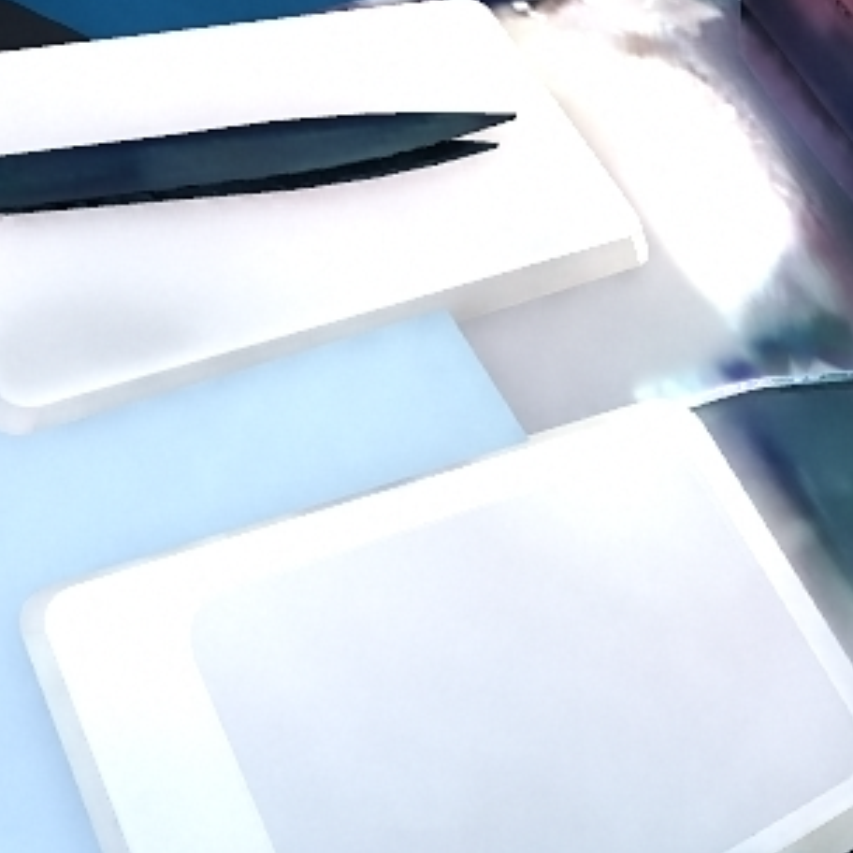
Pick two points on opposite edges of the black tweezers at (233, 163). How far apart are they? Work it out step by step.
Physical size ≈ 1.4 cm
Opposite edges: (230, 126), (237, 195)
Size in pixels = √((237 − 230)² + (195 − 126)²) = 69 px
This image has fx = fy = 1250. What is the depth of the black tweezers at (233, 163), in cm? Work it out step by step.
Depth = focal length × physical size ÷ size in pixels = 1250 × 1.4 ÷ 69 = 25.4 cm
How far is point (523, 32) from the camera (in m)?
0.325
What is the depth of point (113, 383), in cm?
21.5
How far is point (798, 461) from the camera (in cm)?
28.5
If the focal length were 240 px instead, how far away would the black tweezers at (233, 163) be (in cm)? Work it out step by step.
Depth = focal length × physical size ÷ size in pixels = 240 × 1.4 ÷ 69 = 4.9 cm
